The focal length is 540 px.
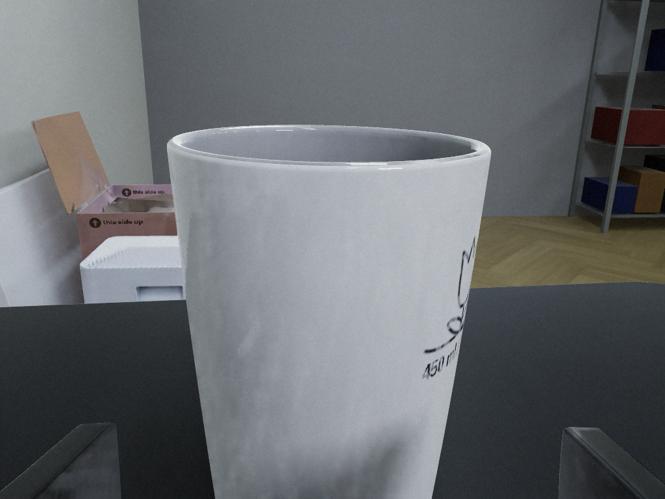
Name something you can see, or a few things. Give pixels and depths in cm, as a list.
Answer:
- white mug (328, 275): 11.4 cm

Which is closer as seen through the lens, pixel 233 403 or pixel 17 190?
pixel 233 403

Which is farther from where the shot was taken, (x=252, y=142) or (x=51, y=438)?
(x=51, y=438)

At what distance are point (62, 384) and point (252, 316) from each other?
185mm

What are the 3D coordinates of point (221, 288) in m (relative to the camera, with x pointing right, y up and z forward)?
(-0.025, -0.009, 0.123)

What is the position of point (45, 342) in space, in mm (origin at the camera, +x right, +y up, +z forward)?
(-160, -52, 300)

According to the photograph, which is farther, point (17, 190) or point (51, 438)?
point (17, 190)

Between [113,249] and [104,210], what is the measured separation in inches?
21.25

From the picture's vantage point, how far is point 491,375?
27.4 cm

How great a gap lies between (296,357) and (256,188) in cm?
3.9

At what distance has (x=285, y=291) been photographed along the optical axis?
0.116 m

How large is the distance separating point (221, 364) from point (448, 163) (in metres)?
0.072

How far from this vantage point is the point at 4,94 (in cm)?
153.3

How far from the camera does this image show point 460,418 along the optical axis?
0.240 meters

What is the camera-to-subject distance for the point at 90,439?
95mm

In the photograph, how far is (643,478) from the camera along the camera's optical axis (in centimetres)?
8.2

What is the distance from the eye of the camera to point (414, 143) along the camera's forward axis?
0.174 m

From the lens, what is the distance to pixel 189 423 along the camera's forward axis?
23.3 cm
